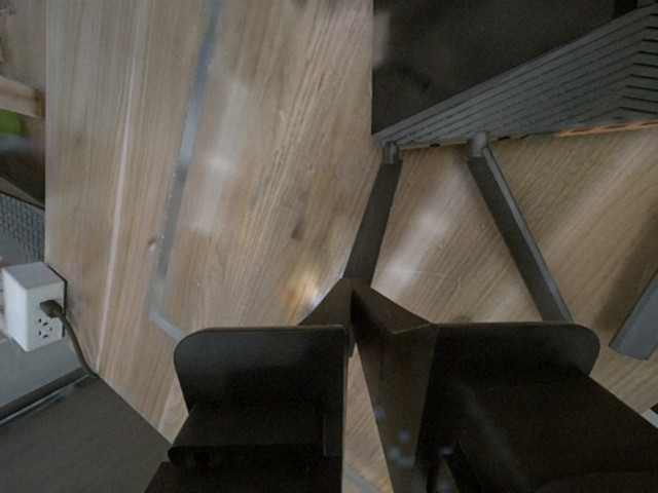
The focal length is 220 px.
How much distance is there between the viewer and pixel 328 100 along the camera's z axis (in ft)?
0.62

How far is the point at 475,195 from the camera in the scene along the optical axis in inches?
6.61

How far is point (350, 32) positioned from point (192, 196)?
0.745 feet

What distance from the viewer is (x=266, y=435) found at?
3.4 centimetres

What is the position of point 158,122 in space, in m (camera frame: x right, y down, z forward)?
(-0.199, -0.145, 0.254)

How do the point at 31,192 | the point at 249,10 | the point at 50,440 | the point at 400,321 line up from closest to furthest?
the point at 400,321 → the point at 249,10 → the point at 31,192 → the point at 50,440

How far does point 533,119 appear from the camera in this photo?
0.13m

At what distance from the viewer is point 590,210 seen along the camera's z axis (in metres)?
0.15

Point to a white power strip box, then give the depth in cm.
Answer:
(28, 319), 36.2 cm

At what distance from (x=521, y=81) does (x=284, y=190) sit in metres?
0.18

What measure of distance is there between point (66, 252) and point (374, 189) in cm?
52.7

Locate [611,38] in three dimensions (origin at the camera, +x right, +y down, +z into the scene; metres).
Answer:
(0.139, -0.102, 0.107)

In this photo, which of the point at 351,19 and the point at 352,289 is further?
the point at 351,19

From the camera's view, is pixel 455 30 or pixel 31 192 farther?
pixel 31 192

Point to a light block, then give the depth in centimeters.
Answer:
(16,97), 35.4 centimeters

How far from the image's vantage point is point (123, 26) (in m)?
0.24

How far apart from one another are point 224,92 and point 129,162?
172 millimetres

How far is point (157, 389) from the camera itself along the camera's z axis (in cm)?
35.6

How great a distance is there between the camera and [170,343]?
32.4 cm
